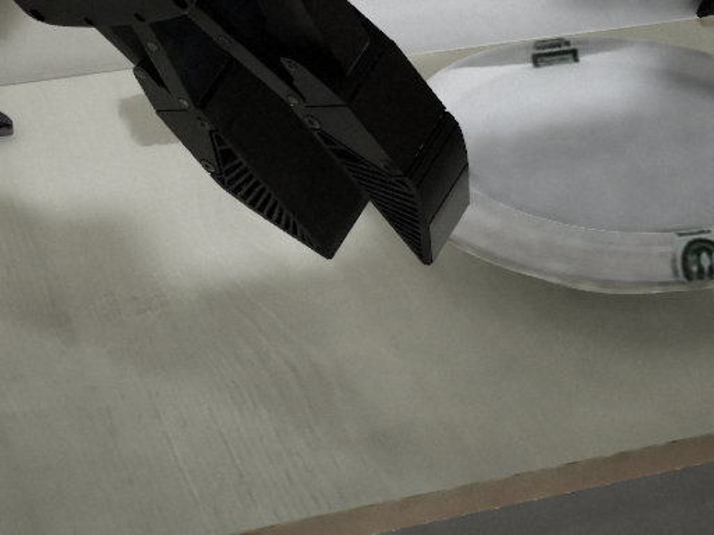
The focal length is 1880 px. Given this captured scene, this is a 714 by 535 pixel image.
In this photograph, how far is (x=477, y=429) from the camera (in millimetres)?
734

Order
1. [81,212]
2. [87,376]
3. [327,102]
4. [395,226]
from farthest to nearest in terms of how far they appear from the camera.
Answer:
[81,212], [87,376], [395,226], [327,102]

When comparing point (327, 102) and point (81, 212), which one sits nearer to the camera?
point (327, 102)

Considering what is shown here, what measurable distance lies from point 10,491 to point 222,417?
0.089 meters

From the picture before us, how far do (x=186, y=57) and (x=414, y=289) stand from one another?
26.8cm

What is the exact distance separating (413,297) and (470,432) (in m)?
0.096

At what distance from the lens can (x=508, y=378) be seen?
762 mm

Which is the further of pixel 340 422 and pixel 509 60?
pixel 509 60

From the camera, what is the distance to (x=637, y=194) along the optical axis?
813 millimetres

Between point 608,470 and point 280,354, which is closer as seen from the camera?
point 608,470

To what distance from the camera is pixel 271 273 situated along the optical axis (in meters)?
0.824

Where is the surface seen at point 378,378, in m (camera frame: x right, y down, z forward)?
(0.009, 0.045, 0.761)

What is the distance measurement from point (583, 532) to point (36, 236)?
295 millimetres

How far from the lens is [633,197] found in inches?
31.91

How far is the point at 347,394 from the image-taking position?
75.1 centimetres

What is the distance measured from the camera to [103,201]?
0.872 m

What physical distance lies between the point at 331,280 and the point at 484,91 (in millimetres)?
133

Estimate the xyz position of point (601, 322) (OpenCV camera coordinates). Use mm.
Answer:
(104, 23, 797)

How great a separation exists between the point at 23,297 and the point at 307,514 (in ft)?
0.612

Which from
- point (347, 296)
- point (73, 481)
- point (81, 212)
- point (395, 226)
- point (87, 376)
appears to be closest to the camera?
point (395, 226)

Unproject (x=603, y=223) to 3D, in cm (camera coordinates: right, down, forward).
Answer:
(10.4, -1.8, 79.2)

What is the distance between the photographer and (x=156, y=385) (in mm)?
754

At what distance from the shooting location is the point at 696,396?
2.476ft
